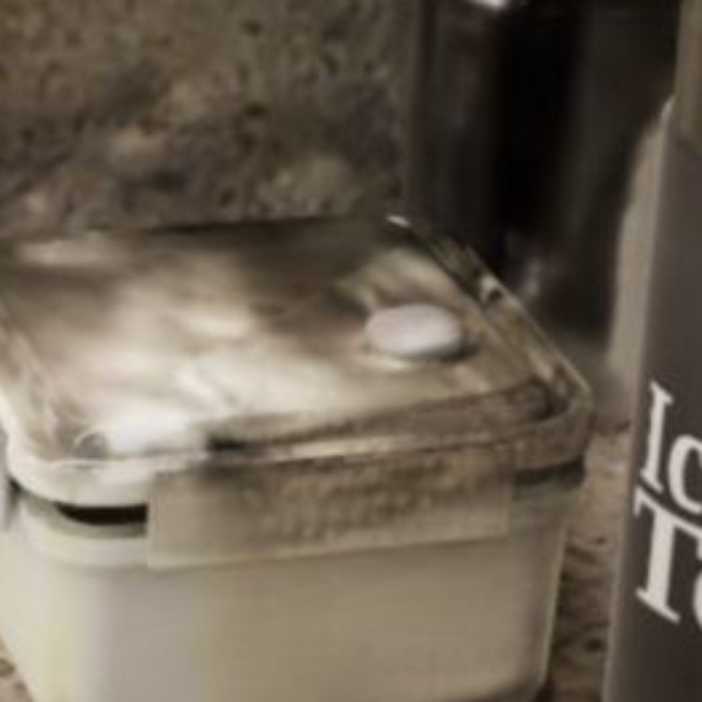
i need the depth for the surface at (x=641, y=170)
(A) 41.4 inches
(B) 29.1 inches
A
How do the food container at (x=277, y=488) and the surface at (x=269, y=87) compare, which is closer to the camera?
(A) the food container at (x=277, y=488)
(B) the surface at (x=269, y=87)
A
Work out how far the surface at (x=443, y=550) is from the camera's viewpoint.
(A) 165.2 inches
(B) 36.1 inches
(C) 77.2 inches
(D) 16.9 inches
B
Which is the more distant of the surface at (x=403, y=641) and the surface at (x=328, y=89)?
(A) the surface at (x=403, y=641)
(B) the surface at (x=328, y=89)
B
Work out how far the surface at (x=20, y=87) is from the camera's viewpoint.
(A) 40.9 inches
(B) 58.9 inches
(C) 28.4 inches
A
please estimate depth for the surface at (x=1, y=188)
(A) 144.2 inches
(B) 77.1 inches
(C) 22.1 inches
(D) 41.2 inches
D
